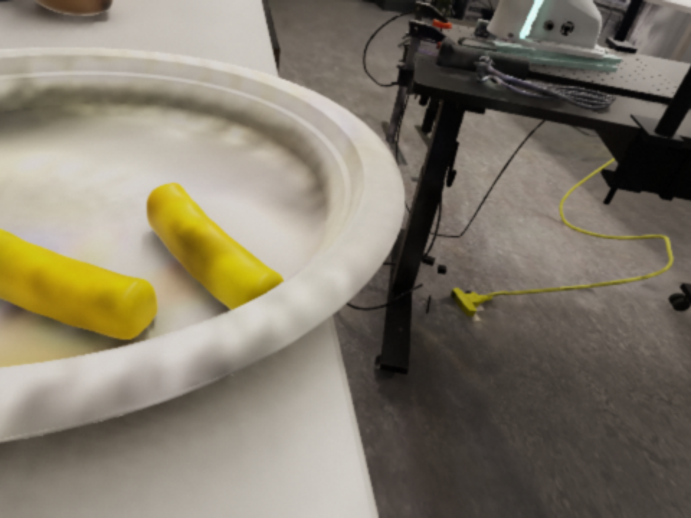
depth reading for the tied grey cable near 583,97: 72.1cm.
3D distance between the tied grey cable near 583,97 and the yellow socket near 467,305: 80.0cm.
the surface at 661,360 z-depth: 139.2cm.
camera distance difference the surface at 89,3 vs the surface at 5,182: 14.2cm.
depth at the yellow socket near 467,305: 141.5cm.
